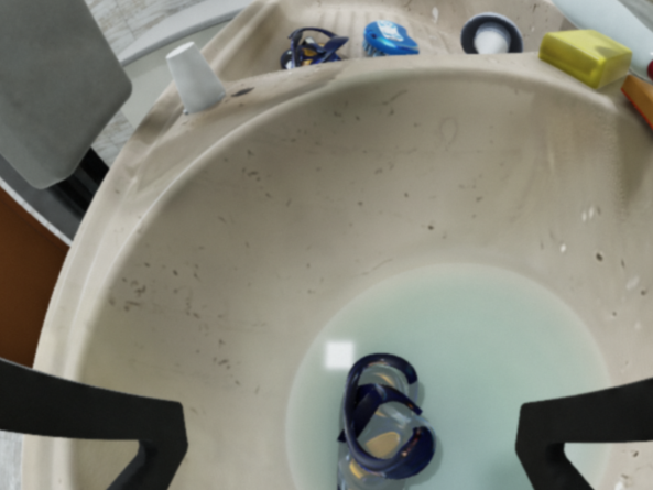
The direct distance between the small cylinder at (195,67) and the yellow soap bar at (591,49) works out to 30 cm.
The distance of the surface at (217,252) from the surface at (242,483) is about 17 cm.
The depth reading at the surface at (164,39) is 70 cm.
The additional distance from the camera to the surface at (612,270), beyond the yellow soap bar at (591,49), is 5 cm.
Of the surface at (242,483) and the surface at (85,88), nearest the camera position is the surface at (242,483).
